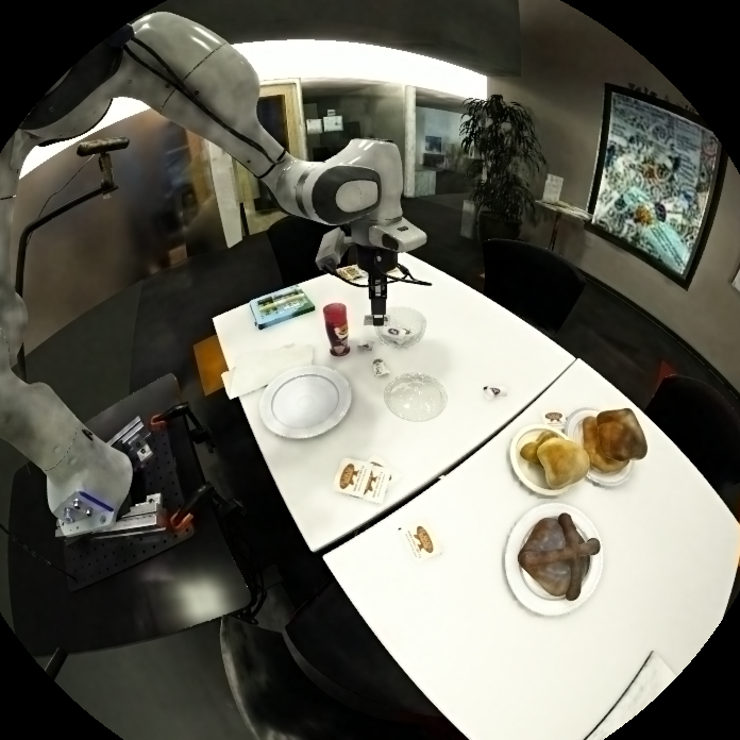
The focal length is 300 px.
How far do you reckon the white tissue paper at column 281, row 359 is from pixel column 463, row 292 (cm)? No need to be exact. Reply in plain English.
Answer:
The vector from the white tissue paper at column 281, row 359 to pixel column 463, row 292 has a length of 58 centimeters.
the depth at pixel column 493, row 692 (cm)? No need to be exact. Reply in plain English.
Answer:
The distance between the lens and pixel column 493, row 692 is 20 centimeters.
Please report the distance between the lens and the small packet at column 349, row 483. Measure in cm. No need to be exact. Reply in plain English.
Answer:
The distance between the lens and the small packet at column 349, row 483 is 45 centimeters.
